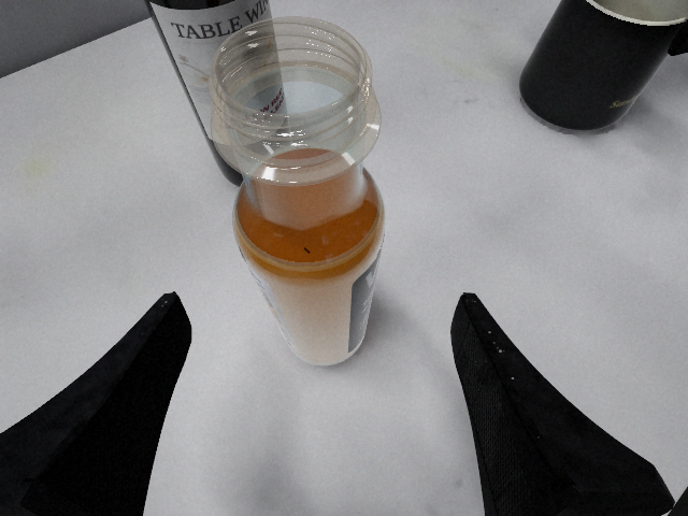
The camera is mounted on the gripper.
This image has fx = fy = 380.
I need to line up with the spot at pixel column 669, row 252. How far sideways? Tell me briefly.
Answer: From here, 0.244 m to the right.
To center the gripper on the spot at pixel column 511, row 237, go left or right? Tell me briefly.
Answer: right
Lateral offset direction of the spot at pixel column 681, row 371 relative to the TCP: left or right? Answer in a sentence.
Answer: I'd say right.
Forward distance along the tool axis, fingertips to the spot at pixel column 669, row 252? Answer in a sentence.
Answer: I'd say 0.115 m.
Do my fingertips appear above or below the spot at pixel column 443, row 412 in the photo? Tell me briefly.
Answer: The fingertips appear above the spot at pixel column 443, row 412 in the photo.
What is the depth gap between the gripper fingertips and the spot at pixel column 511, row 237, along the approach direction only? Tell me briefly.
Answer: Something like 0.126 m.
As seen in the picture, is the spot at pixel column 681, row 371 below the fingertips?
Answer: Yes.
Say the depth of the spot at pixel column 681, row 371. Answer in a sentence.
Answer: The spot at pixel column 681, row 371 sits about 0.235 m away.
